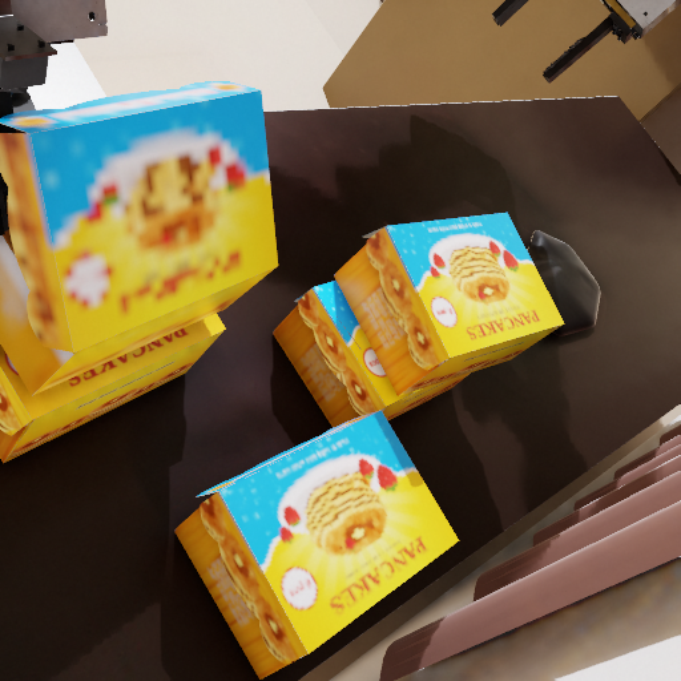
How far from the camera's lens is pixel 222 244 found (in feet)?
1.691

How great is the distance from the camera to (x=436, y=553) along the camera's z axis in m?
0.610

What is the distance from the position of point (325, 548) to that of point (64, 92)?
38.74 inches

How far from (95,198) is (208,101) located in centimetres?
9.5

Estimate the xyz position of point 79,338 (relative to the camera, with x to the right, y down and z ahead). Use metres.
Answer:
(-0.137, -0.001, 0.443)

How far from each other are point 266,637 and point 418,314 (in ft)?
0.838

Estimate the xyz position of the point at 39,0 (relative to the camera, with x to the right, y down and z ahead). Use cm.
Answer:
(-14.7, -16.6, 41.4)

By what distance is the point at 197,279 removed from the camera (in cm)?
50.4

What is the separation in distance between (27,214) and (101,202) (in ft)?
0.124

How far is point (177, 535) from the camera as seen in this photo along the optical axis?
581mm

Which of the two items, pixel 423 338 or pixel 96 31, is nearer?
pixel 96 31

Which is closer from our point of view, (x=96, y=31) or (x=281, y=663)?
(x=96, y=31)

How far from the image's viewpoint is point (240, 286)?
1.802 ft

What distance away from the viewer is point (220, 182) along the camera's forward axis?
50.4cm

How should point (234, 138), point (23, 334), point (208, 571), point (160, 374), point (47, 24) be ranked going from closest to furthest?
1. point (47, 24)
2. point (23, 334)
3. point (234, 138)
4. point (208, 571)
5. point (160, 374)

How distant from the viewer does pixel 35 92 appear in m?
1.255

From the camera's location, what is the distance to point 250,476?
0.551 m
